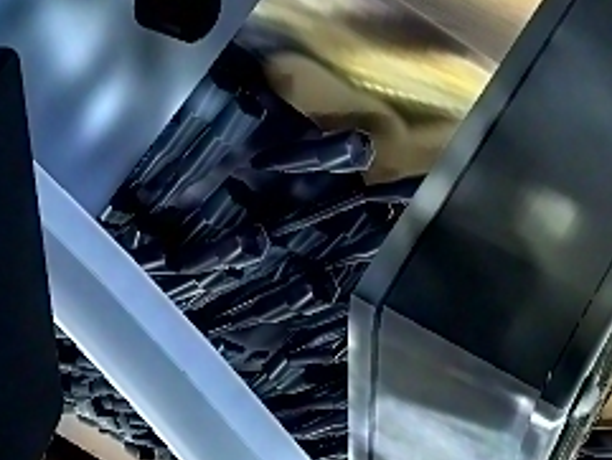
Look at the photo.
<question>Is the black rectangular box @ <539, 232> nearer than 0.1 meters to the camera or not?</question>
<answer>Nope.</answer>
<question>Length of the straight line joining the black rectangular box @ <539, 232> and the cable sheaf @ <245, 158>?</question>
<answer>Close to 0.230 meters.</answer>
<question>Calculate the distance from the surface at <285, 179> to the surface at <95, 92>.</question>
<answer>It comes to 0.160 meters.</answer>
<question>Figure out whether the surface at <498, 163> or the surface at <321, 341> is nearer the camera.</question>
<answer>Pretty sure it's the surface at <498, 163>.</answer>
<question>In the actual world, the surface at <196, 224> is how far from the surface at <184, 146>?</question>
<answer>Roughly 0.027 meters in a straight line.</answer>
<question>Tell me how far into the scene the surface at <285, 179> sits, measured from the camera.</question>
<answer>Looks like 0.443 meters.</answer>
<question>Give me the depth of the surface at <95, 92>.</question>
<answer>The depth is 0.288 meters.</answer>
